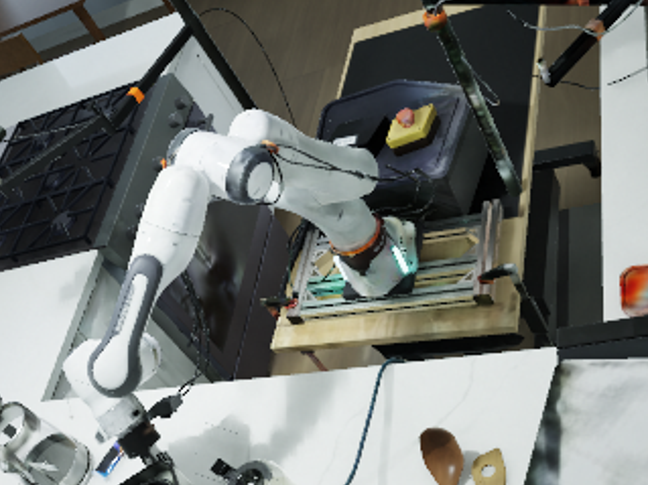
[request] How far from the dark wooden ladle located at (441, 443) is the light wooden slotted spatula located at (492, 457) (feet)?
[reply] 0.3 feet
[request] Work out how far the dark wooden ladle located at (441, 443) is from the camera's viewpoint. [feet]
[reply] 5.2 feet
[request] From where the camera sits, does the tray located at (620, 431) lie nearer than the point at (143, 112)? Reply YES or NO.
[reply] YES
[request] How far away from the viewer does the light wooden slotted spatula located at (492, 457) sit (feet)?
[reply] 5.1 feet
